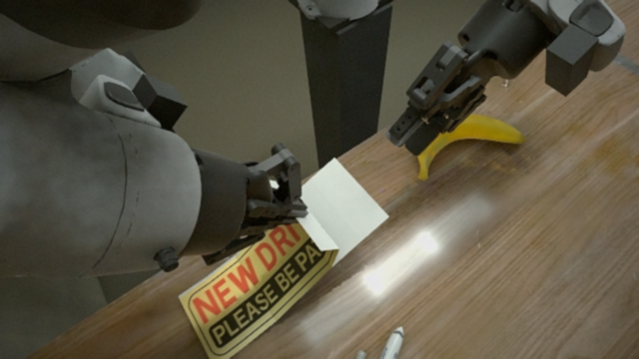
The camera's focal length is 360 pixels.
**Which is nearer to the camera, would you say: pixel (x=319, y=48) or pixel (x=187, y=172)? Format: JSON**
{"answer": "pixel (x=187, y=172)"}

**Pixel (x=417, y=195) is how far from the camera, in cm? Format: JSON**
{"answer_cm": 51.2}

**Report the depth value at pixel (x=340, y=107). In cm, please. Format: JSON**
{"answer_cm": 88.2}

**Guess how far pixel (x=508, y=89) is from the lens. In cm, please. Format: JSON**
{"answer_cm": 60.1}

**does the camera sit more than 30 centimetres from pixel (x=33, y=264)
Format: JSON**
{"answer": false}

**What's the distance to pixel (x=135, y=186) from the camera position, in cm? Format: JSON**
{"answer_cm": 16.9}

